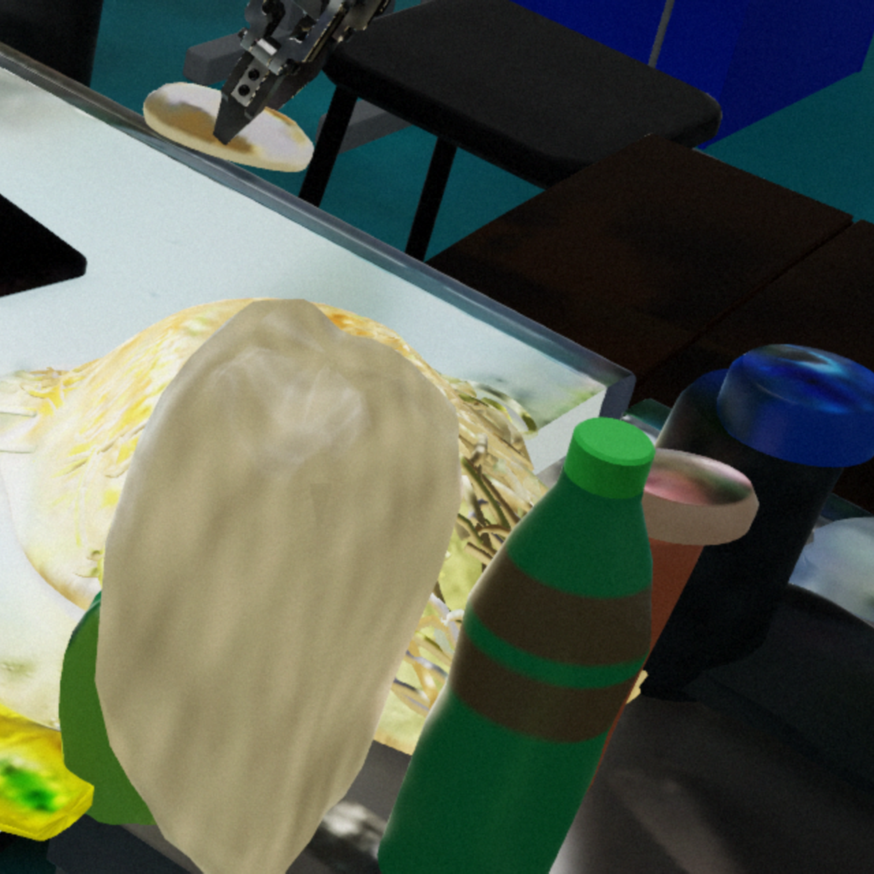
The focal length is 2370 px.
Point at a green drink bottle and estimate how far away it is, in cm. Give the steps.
Position in the image: (505, 724)
Edge pixels: (459, 631), (627, 691)
Apparent span = sqrt((627 - 459)^2 + (691 - 631)^2) = 178 px
Physical span: about 6.6 cm
Depth = focal length * physical span / apparent span = 2370 * 6.6 / 178 = 87.9 cm
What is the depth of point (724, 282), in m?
1.864
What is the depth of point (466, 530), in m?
1.029
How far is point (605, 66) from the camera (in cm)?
238.8
